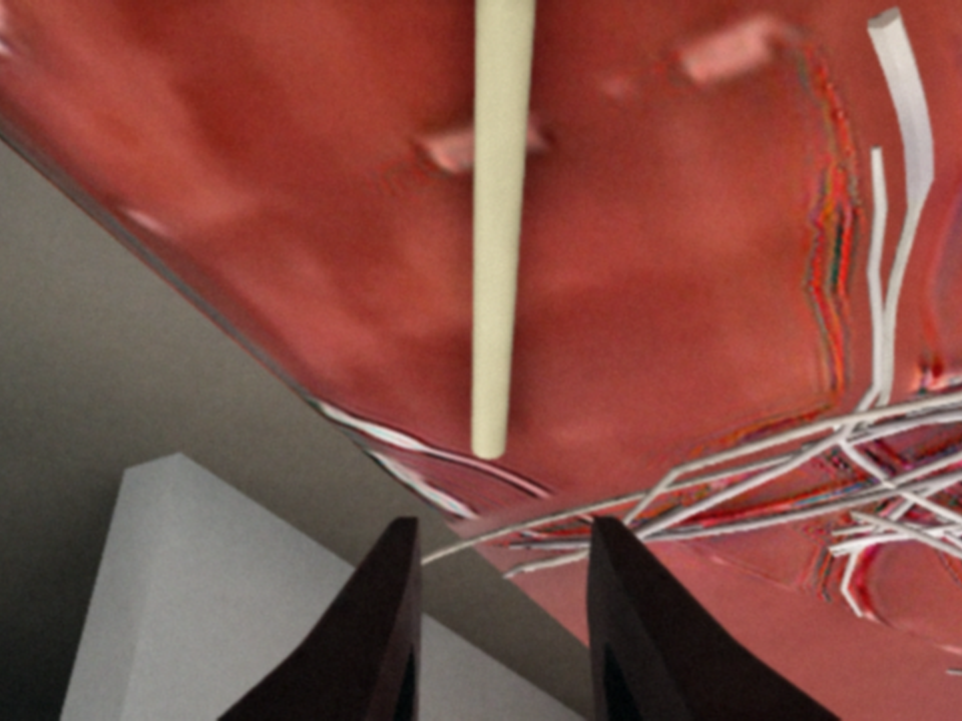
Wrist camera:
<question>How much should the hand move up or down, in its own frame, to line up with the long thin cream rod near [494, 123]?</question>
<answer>Up 1.7 inches.</answer>
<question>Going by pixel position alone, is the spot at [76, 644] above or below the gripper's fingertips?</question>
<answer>Below.</answer>
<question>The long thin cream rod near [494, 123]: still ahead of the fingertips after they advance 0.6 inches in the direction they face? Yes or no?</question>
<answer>Yes.</answer>
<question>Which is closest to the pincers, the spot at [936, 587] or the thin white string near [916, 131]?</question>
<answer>The thin white string near [916, 131].</answer>
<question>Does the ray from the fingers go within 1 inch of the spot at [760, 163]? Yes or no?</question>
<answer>No.</answer>
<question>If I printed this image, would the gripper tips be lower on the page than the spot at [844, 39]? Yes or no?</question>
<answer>Yes.</answer>
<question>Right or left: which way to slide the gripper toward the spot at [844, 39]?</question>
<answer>Right.</answer>
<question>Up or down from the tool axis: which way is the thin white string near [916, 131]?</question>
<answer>Up.</answer>
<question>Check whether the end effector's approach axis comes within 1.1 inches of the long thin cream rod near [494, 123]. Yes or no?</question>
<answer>No.</answer>
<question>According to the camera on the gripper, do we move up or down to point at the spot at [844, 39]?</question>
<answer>Up.</answer>
